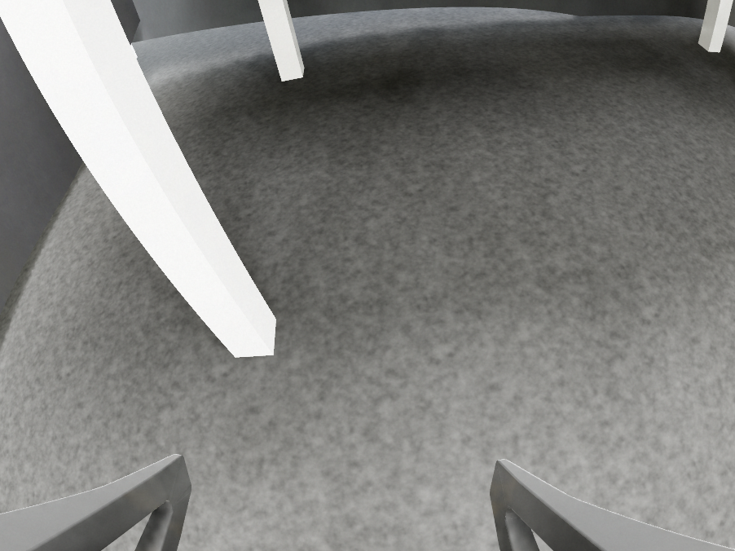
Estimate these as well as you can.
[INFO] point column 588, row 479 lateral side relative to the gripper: right
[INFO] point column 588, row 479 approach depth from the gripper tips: 14 cm
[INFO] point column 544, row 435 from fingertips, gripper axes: 16 cm right / 13 cm down / 18 cm forward
